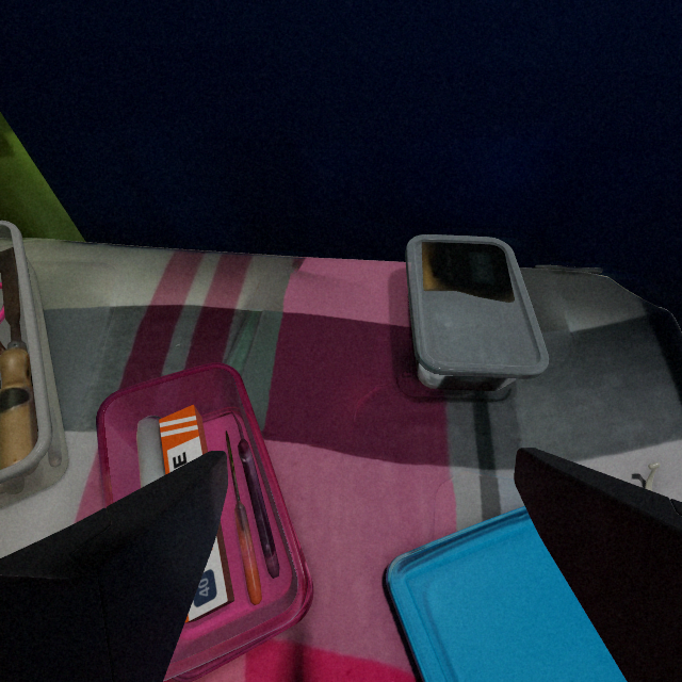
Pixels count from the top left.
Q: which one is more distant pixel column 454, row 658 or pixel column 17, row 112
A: pixel column 17, row 112
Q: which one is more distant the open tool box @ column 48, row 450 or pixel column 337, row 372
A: pixel column 337, row 372
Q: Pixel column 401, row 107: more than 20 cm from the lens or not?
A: yep
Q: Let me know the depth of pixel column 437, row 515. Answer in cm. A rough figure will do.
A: 34 cm
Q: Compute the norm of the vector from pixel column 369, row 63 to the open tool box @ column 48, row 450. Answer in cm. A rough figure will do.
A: 40 cm
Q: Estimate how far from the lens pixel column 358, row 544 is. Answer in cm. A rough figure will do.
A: 33 cm
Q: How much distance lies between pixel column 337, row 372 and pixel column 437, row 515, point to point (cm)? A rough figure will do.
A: 16 cm
